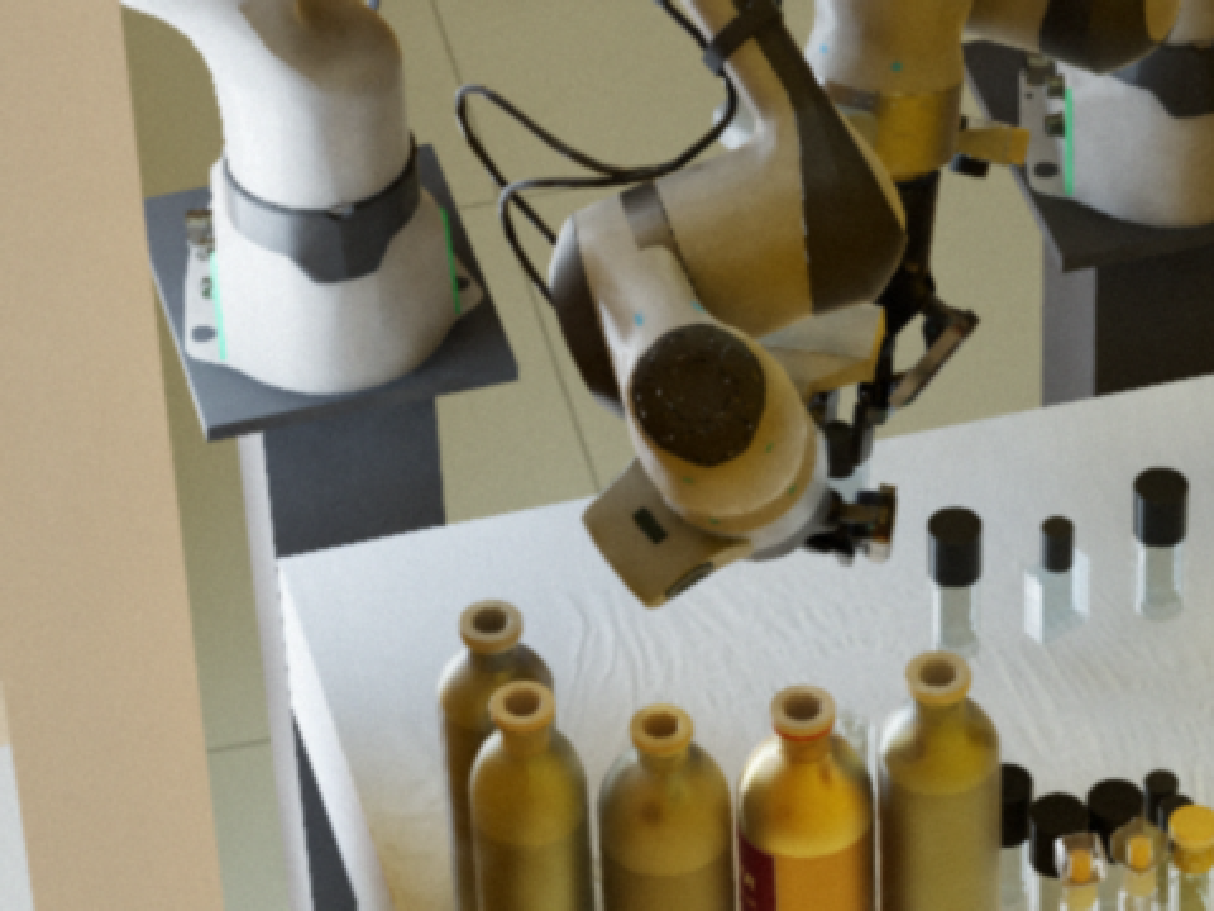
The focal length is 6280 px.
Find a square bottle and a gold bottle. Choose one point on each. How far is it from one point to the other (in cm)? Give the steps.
Square bottle: pixel (1050, 606), depth ≈ 362.2 cm
Gold bottle: pixel (833, 826), depth ≈ 333.0 cm
Gap across the image ≈ 16.7 cm
Depth gap = 362.2 - 333.0 = 29.2 cm
Total distance = sqrt(gap across the image^2 + depth gap^2) = sqrt(16.7^2 + 29.2^2) = 33.6 cm
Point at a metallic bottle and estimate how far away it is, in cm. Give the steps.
Location: (679, 808)
Opposite edges: (600, 824), (732, 824)
Size in the image = 732 - 600 = 132 px
True size ≈ 7.1 cm
Distance = focal length * true size / size in the image = 6280 * 7.1 / 132 = 337.8 cm
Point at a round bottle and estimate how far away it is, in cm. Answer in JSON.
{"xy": [954, 613], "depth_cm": 360.6}
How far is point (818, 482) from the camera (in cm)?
329.1
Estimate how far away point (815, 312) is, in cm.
323.4
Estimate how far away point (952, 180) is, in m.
5.294
